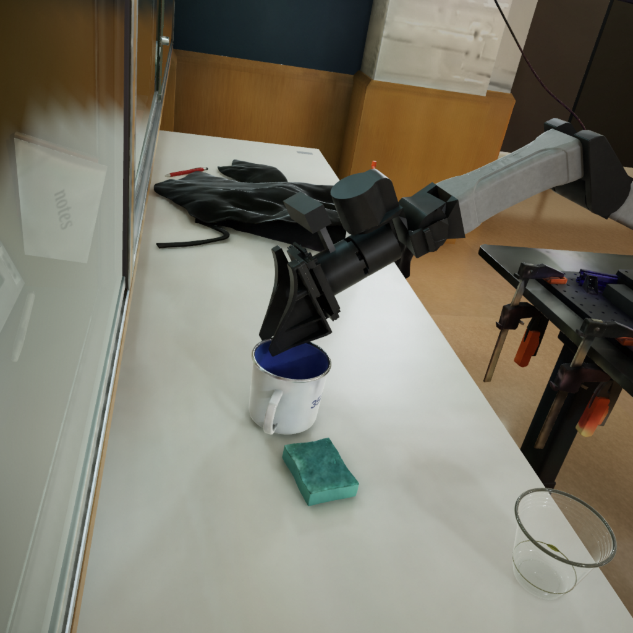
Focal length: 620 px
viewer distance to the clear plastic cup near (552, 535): 643 millimeters
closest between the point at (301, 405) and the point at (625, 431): the point at (301, 405)
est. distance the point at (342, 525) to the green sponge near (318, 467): 71 millimeters
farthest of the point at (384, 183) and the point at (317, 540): the point at (384, 183)
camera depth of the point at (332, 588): 579 millimeters
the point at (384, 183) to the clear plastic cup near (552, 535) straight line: 428 millimeters
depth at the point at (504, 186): 779 millimeters
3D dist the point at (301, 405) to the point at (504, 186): 375 millimeters
